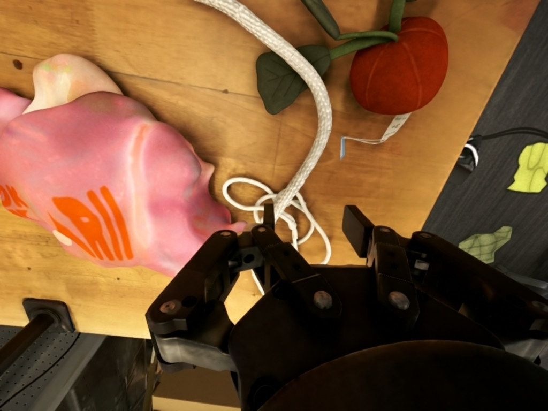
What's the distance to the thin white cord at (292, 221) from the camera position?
297 millimetres
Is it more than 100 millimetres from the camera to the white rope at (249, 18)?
yes
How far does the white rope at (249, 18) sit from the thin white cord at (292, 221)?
213 millimetres
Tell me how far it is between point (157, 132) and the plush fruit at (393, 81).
216 millimetres
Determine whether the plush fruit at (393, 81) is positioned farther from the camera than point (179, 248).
no
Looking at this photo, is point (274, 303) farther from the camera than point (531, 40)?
no
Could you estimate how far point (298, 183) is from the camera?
243 millimetres
